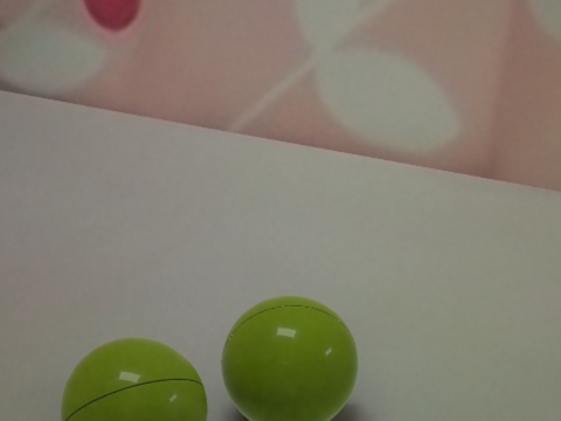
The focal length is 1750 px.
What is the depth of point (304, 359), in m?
0.428
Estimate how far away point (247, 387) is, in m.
0.431
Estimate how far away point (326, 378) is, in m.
0.430
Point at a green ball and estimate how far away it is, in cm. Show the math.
Position in the image: (303, 352)
Edge pixels: (222, 357), (358, 357)
Size in pixels = 358 - 222 = 136 px
Actual size ≈ 3.4 cm
Distance = focal length × actual size / size in pixels = 1750 × 3.4 / 136 = 43.8 cm
